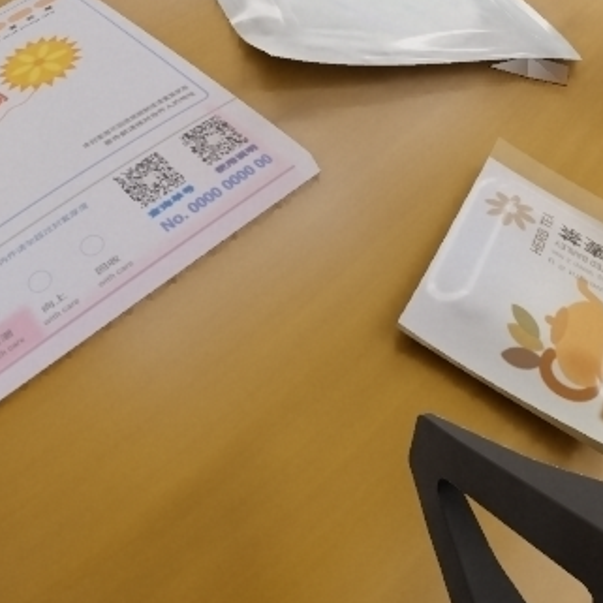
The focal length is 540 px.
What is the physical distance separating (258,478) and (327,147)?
138 mm

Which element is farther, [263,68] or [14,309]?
[263,68]

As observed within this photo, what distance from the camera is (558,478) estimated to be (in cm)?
7.7

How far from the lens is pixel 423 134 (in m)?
0.234

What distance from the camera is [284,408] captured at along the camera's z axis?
173mm

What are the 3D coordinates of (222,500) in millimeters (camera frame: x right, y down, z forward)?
(-22, 61, 158)

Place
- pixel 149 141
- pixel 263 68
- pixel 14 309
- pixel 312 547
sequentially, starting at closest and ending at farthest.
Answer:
pixel 312 547, pixel 14 309, pixel 149 141, pixel 263 68

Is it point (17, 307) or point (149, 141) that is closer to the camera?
point (17, 307)

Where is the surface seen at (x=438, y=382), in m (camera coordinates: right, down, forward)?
(0.047, 0.028, 0.182)

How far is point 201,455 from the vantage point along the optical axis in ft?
0.537

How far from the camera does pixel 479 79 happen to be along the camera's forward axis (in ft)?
0.844

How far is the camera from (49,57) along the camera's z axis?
241mm

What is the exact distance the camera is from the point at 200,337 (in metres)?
0.182

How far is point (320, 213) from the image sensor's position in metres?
0.209

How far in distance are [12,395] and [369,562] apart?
0.129m

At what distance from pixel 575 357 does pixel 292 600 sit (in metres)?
0.120

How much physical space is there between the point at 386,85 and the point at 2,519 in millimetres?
244
